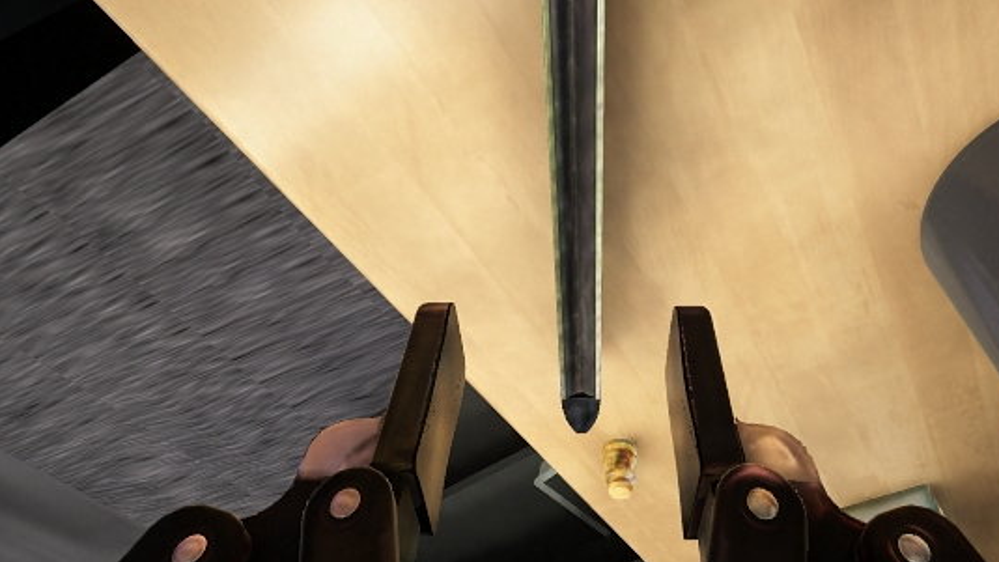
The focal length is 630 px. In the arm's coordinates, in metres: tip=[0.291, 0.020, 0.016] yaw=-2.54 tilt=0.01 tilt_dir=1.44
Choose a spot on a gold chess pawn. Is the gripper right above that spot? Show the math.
Gold chess pawn: at (619, 488)
Going straight down, the gripper lands at: (567, 192)
Offset right in the image ~ 0.021 m
Offset up in the image ~ -0.177 m
Image right, in the arm's axes = (cos(yaw), sin(yaw)) = (cos(-2.54), sin(-2.54)) = (-0.824, -0.566)
Image up, in the arm's axes = (-sin(yaw), cos(yaw)) = (0.566, -0.824)
Move = offset right * image right + offset up * image up = 0.021 * (-0.824, -0.566) + (-0.177) * (0.566, -0.824) = (-0.117, 0.134) m
Target = tip + move = (0.291, 0.020) + (-0.117, 0.134) = (0.174, 0.154) m
Length of the move = sqrt((-0.117)**2 + 0.134**2) = 0.178 m
Lined up (within 0.02 m)? 0.178 >= 0.02, so no
